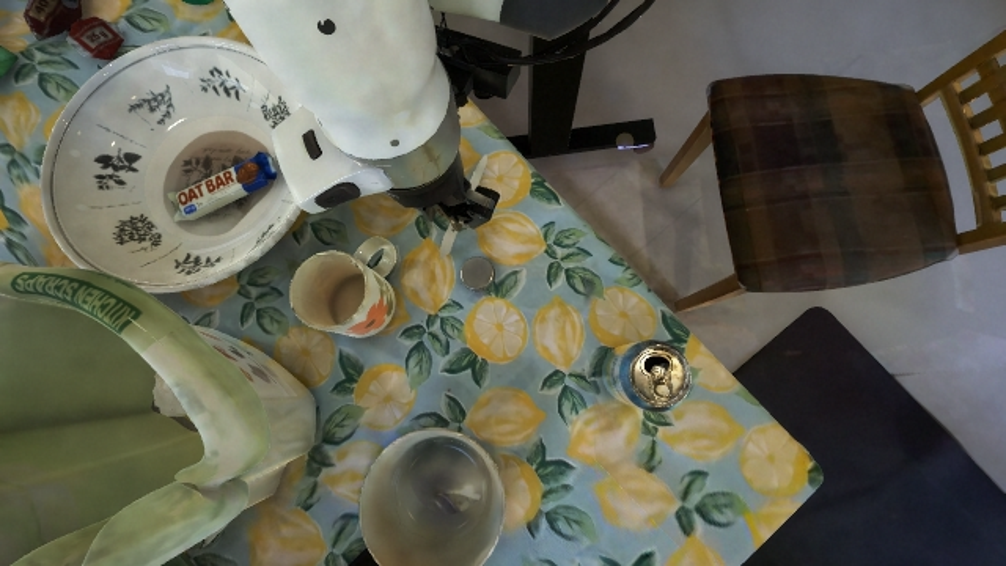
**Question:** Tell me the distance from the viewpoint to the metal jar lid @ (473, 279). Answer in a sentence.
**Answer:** The camera's distance to the metal jar lid @ (473, 279) comes out to 52.3 centimeters.

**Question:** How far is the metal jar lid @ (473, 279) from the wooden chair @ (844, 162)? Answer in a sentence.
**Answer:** The estimated distance from the wooden chair @ (844, 162) to the metal jar lid @ (473, 279) is 80.6 centimeters.

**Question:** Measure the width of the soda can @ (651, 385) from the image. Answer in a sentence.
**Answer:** Side to side, the width of the soda can @ (651, 385) is about 6.3 centimeters.

